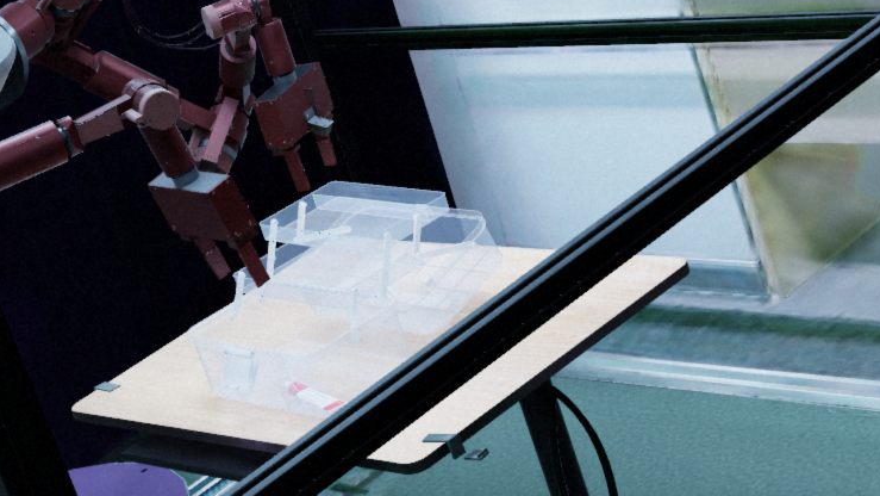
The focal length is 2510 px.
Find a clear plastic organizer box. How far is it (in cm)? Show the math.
Location: (406, 270)
Opposite edges: (208, 382), (448, 206)
Size in the image = √((448 − 208)² + (382 − 206)²) = 298 px
Real size ≈ 43.9 cm
Depth = focal length × real size / size in the image = 2510 × 43.9 / 298 = 369.8 cm
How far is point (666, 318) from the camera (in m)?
4.963
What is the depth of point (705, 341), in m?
4.801
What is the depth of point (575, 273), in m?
2.557
